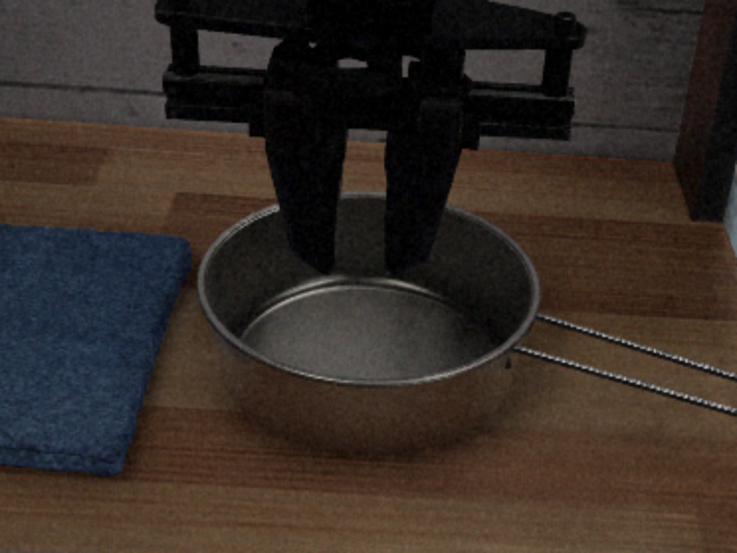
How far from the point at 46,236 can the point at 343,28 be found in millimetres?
179

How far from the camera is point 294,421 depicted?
1.123 ft

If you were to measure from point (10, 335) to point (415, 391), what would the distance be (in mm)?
130

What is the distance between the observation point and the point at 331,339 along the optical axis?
1.285 feet

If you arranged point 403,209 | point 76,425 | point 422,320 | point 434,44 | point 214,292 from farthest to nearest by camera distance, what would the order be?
point 422,320 > point 214,292 > point 76,425 > point 403,209 > point 434,44

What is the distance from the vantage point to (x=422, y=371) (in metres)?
0.38

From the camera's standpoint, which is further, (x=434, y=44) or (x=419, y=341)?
(x=419, y=341)

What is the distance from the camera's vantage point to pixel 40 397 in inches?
13.98

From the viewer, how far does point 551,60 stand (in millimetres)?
300

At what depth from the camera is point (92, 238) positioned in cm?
42.7

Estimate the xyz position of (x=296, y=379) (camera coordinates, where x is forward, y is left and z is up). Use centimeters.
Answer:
(33.1, 1.9, -2.7)

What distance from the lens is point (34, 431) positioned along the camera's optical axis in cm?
34.1

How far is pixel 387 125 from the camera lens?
1.018ft

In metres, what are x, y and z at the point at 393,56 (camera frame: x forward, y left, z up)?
(0.294, -0.006, 0.052)

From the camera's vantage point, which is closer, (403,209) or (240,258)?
(403,209)

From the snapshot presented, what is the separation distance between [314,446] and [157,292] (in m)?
0.09
